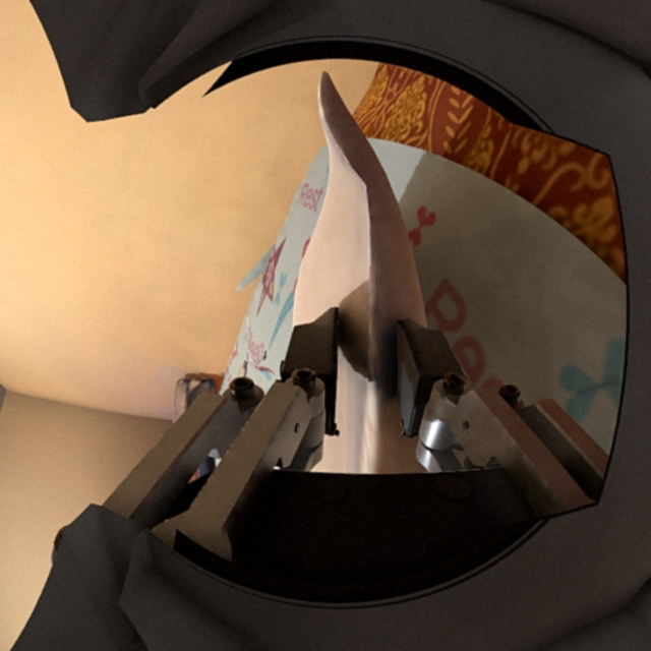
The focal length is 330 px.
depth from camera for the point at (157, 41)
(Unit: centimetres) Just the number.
1.2
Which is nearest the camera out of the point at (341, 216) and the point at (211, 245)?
point at (341, 216)
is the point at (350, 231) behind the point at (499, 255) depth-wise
no
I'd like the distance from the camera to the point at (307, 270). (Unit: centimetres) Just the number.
19.2
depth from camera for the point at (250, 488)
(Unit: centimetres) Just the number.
3.9
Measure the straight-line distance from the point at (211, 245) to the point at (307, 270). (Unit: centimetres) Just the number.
117.8
